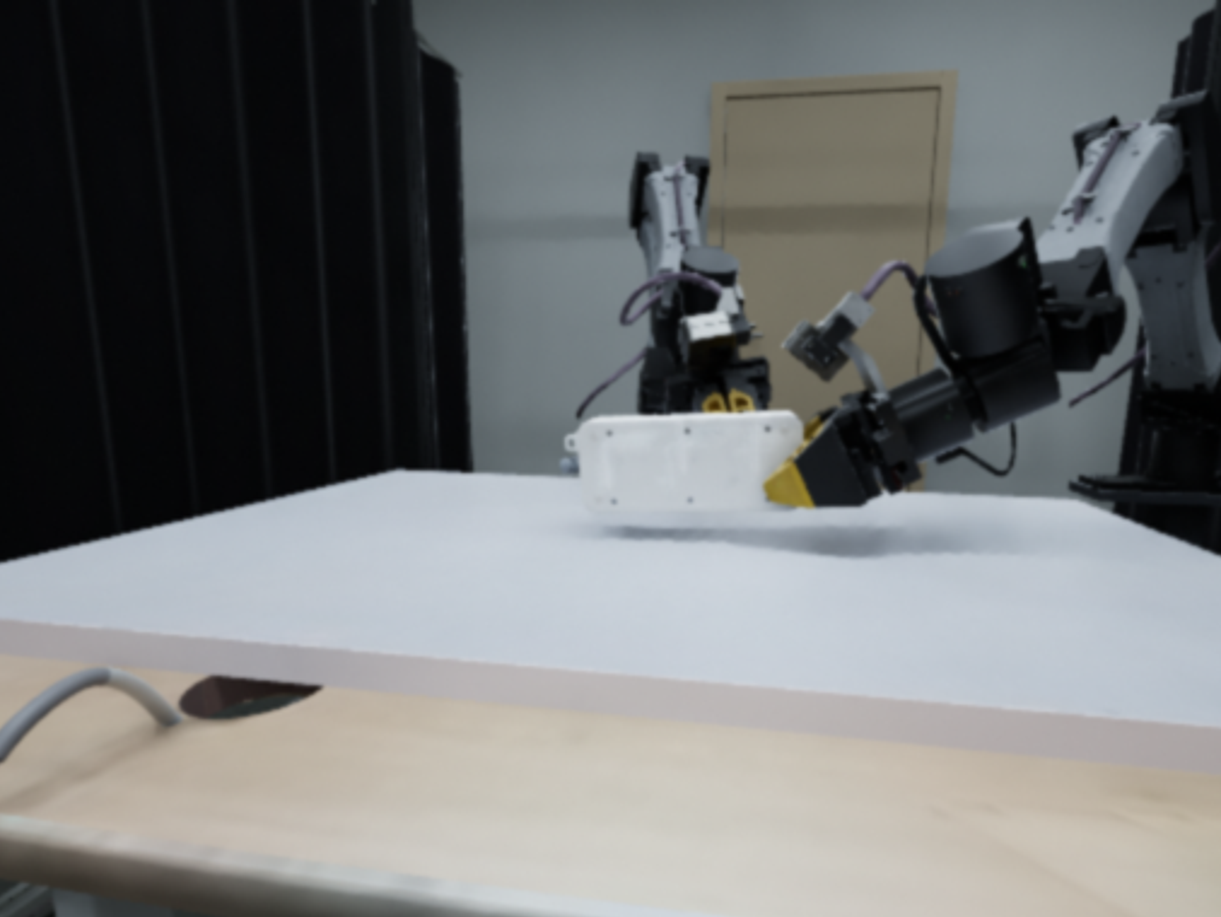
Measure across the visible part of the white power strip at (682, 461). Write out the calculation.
Physical span ≈ 17.0 cm
Opposite edges: (560, 464), (786, 460)
Span in the image = √((786 − 560)² + (464 − 460)²) = 226 px
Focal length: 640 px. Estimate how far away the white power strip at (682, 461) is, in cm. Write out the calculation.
Distance = focal length × physical span ÷ span in the image = 640 × 17.0 ÷ 226 = 48.1 cm
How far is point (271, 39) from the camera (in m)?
1.59
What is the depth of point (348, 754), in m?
0.24
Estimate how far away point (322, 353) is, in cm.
179.1
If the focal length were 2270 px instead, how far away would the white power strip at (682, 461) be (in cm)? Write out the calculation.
Distance = focal length × physical span ÷ span in the image = 2270 × 17.0 ÷ 226 = 170.8 cm
